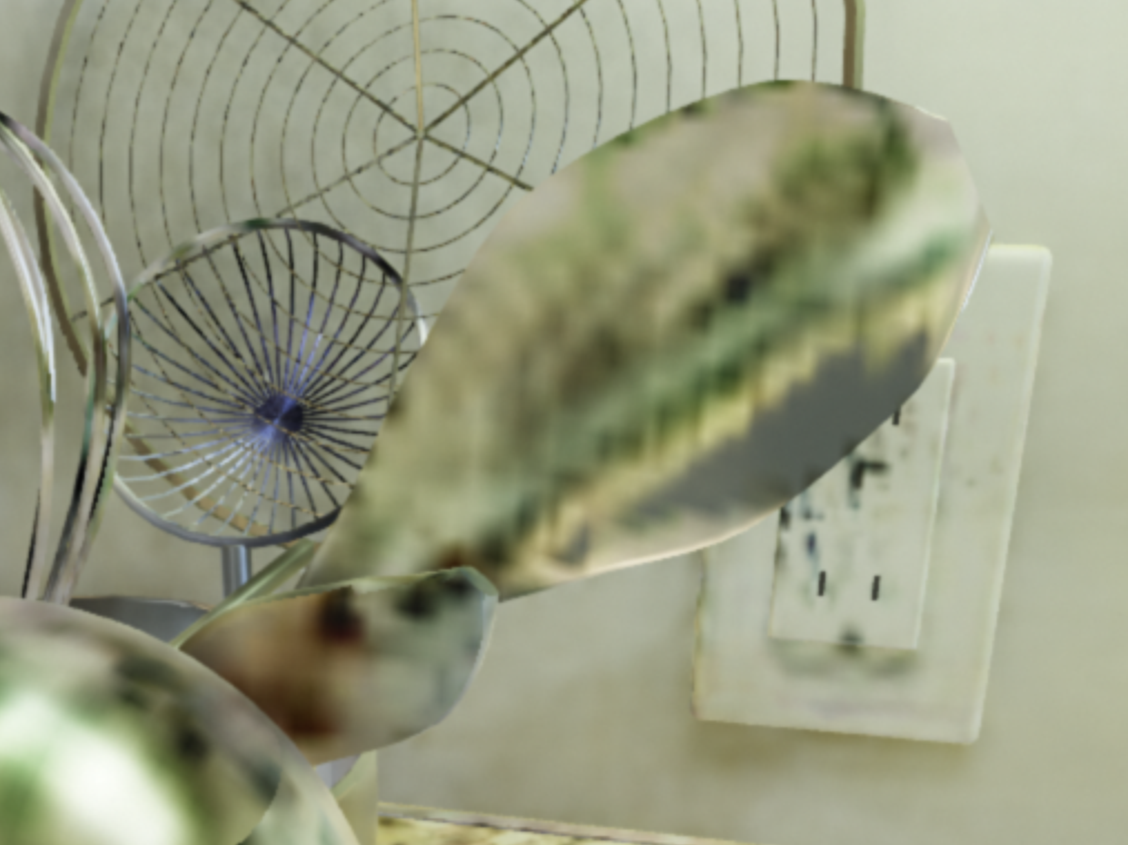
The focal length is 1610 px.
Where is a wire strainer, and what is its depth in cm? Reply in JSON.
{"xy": [274, 408], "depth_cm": 33.7}
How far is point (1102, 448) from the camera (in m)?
0.35
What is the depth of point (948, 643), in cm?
37.1
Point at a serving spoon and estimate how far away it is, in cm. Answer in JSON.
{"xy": [746, 236], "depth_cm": 21.6}
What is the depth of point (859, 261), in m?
0.21
